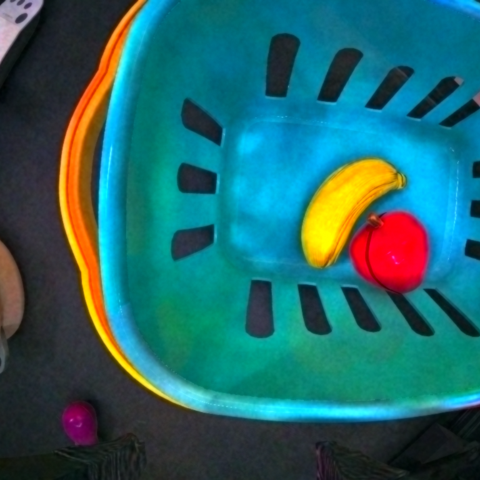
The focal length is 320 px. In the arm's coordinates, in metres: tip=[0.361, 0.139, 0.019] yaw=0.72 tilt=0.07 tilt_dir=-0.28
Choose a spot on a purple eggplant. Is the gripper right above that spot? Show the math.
Purple eggplant: at (86, 429)
Where the gripper would land: (234, 399)
Error right in the picture: about -0.147 m
Error up in the picture: about -0.122 m
Picture right, in the arm's axes = (cos(yaw), sin(yaw)) = (cos(0.72), sin(0.72)) = (0.752, 0.659)
Picture up, in the arm's axes = (-sin(yaw), cos(yaw)) = (-0.659, 0.752)
Move = error right * picture right + error up * picture up = -0.147 * (0.752, 0.659) + (-0.122) * (-0.659, 0.752) = (-0.030, -0.189) m
Target = tip + move = (0.361, 0.139) + (-0.030, -0.189) = (0.331, -0.050) m
Distance to move = sqrt((-0.030)^2 + (-0.189)^2) = 0.191 m
Lined up (within 0.02 m)? 0.191 >= 0.02, so no
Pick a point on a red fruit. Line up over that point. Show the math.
Red fruit: at (404, 246)
Where the gripper would land: (234, 399)
Error right in the picture: about 0.093 m
Error up in the picture: about 0.046 m
Picture right, in the arm's axes = (cos(yaw), sin(yaw)) = (cos(0.72), sin(0.72)) = (0.752, 0.659)
Picture up, in the arm's axes = (-sin(yaw), cos(yaw)) = (-0.659, 0.752)
Move = error right * picture right + error up * picture up = 0.093 * (0.752, 0.659) + 0.046 * (-0.659, 0.752) = (0.040, 0.096) m
Target = tip + move = (0.361, 0.139) + (0.040, 0.096) = (0.401, 0.235) m
Distance to move = sqrt(0.040^2 + 0.096^2) = 0.104 m
Lined up already (within 0.02 m)? 0.104 >= 0.02, so no
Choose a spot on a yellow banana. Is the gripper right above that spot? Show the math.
Yellow banana: at (319, 229)
Where the gripper would land: (234, 399)
Error right in the picture: about 0.047 m
Error up in the picture: about 0.053 m
Picture right, in the arm's axes = (cos(yaw), sin(yaw)) = (cos(0.72), sin(0.72)) = (0.752, 0.659)
Picture up, in the arm's axes = (-sin(yaw), cos(yaw)) = (-0.659, 0.752)
Move = error right * picture right + error up * picture up = 0.047 * (0.752, 0.659) + 0.053 * (-0.659, 0.752) = (0.000, 0.071) m
Target = tip + move = (0.361, 0.139) + (0.000, 0.071) = (0.361, 0.210) m
Distance to move = sqrt(0.000^2 + 0.071^2) = 0.071 m
Lined up (within 0.02 m)? 0.071 >= 0.02, so no
